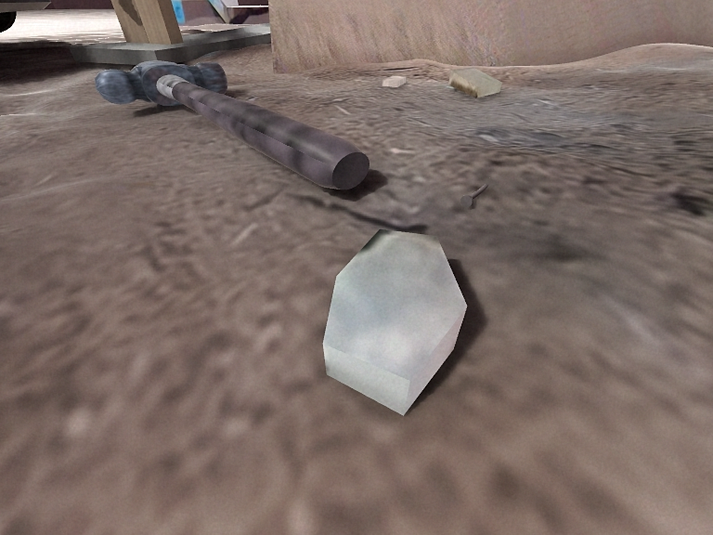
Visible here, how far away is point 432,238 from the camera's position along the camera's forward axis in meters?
0.091

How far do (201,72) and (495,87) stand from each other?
25.7cm

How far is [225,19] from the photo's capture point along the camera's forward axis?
1117 mm

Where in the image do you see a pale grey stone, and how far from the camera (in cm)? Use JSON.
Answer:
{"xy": [393, 303], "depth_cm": 7.4}

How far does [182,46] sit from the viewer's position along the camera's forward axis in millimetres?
422

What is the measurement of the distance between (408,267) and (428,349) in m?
0.025

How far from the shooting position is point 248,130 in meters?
0.164

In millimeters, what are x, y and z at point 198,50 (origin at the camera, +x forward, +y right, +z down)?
(449, -223, -306)

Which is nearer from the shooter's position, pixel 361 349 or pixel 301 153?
pixel 361 349

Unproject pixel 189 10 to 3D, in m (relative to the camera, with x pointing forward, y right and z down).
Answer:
(0.988, -0.517, -0.797)

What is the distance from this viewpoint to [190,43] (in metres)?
0.466

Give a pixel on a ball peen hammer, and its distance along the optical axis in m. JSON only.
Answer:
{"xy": [239, 116], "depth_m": 0.171}

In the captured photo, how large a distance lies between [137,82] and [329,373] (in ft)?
0.929

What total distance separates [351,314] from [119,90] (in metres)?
0.275

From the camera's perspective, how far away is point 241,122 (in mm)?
168

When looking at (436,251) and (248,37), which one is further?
(248,37)

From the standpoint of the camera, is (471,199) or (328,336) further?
(471,199)

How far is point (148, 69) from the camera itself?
0.784 ft

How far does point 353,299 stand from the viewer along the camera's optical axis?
0.076 m
